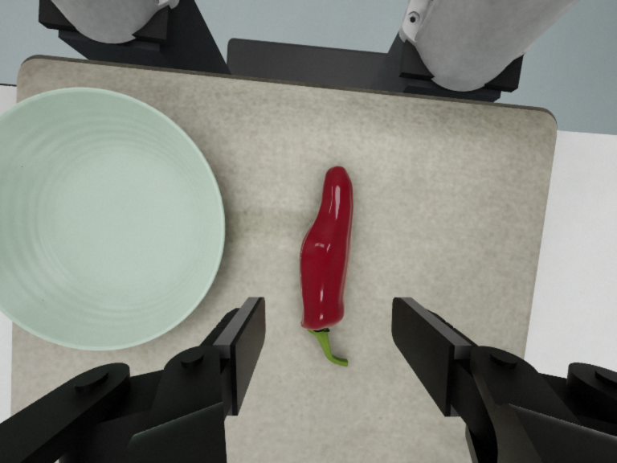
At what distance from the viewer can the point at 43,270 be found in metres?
0.169

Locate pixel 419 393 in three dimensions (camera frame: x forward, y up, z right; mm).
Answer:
(196, -159, 109)

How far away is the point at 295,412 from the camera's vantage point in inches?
7.67

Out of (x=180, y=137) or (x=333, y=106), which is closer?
(x=180, y=137)

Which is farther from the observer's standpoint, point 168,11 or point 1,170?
point 168,11

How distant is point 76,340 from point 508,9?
0.488 m

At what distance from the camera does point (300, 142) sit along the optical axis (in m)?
0.180

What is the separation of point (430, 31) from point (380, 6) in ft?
3.468

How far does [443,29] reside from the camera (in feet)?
0.801

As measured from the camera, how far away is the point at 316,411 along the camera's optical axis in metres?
0.195

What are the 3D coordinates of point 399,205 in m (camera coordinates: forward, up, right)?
(0.185, 0.024, 0.084)

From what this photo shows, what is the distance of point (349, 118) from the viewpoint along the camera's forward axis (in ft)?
0.598

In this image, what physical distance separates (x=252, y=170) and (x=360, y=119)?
0.356 ft

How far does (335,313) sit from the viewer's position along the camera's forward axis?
157mm

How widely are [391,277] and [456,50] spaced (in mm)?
295

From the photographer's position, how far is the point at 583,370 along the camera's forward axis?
0.153 ft

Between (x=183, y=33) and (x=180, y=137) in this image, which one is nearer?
(x=180, y=137)
